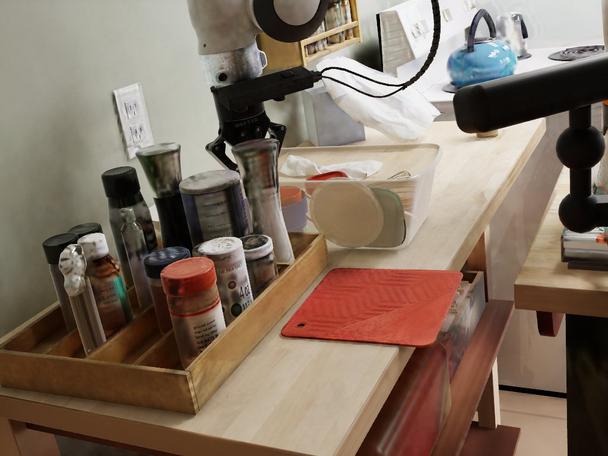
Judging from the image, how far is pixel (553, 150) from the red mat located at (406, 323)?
The distance is about 1171 mm.
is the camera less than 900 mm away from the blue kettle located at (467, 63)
no
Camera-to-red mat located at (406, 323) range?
Around 830 mm.
